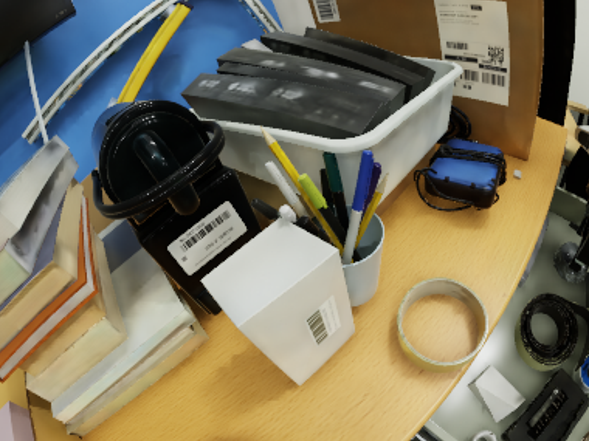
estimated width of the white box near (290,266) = 73 mm
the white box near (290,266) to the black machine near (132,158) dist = 143 mm
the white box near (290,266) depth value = 166 mm
